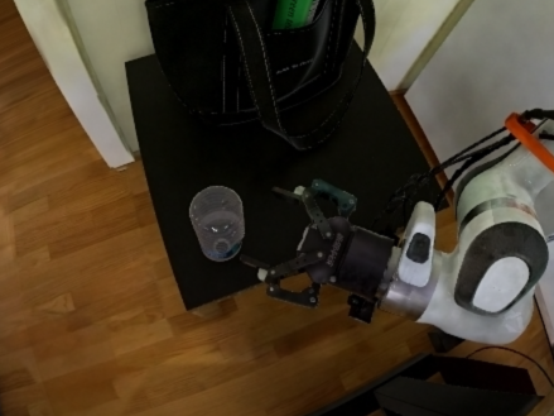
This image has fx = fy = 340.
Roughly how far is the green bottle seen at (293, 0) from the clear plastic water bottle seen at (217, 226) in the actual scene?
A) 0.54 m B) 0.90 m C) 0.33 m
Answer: C
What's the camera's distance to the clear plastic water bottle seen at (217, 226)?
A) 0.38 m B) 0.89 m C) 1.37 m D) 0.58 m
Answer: A
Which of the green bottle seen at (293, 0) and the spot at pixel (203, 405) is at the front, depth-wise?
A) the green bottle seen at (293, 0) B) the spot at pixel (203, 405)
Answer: A
